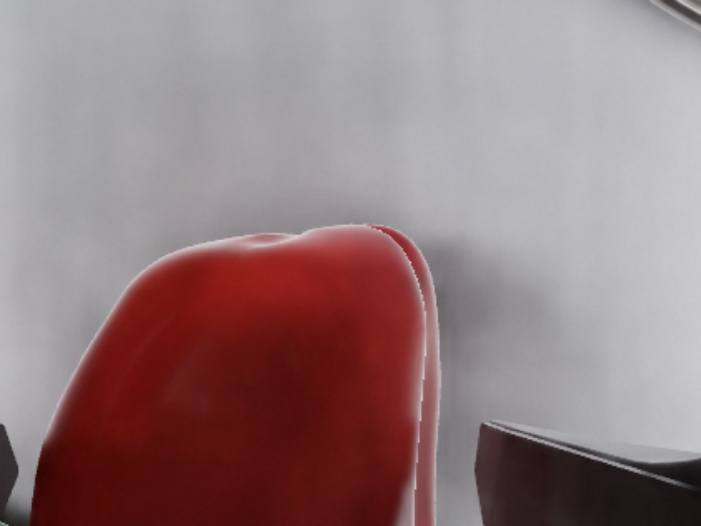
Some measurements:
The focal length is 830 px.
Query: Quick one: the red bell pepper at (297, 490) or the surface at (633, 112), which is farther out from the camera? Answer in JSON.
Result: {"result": "surface at (633, 112)"}
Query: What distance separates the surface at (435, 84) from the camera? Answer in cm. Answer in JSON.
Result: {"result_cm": 14.7}
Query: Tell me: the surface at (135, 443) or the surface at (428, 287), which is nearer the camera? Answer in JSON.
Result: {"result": "surface at (135, 443)"}
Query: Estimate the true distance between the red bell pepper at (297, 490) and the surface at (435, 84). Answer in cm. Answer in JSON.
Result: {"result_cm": 7.7}
